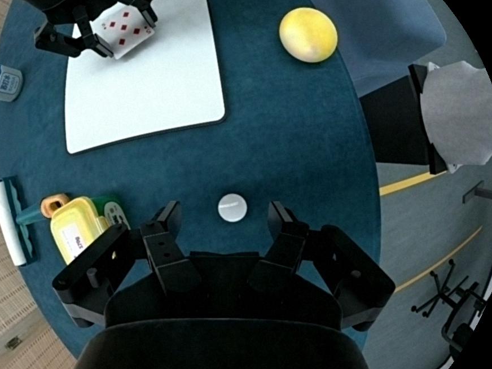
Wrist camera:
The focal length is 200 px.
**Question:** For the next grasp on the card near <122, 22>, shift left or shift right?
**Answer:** left

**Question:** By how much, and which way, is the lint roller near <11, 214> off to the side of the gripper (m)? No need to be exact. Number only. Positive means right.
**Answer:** -0.37

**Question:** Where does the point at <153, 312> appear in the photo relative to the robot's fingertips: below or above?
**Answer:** Below.

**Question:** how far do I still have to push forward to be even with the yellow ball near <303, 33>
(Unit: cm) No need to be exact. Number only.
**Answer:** 4

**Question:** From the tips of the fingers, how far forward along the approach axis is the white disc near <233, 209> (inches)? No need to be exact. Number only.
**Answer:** 2

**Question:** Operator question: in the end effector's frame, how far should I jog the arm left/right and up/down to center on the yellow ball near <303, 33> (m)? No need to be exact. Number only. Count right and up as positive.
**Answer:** [0.07, 0.16]

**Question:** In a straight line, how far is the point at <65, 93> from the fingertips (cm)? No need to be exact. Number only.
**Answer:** 28

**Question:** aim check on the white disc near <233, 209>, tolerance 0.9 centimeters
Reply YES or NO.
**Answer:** NO.

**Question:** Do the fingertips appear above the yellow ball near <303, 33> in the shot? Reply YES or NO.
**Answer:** NO.

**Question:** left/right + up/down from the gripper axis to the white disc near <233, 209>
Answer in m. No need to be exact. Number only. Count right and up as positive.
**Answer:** [0.01, -0.02]

